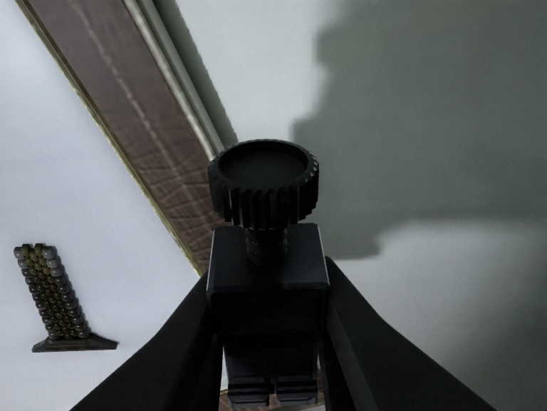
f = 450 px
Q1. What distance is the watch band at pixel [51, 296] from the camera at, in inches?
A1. 6.3 inches.

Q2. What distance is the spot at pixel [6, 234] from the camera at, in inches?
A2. 5.8 inches.

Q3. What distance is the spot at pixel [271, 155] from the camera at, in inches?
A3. 3.5 inches.

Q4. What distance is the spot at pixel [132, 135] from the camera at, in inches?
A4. 4.8 inches.

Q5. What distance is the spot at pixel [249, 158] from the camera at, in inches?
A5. 3.4 inches.

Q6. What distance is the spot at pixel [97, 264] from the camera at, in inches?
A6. 6.1 inches.

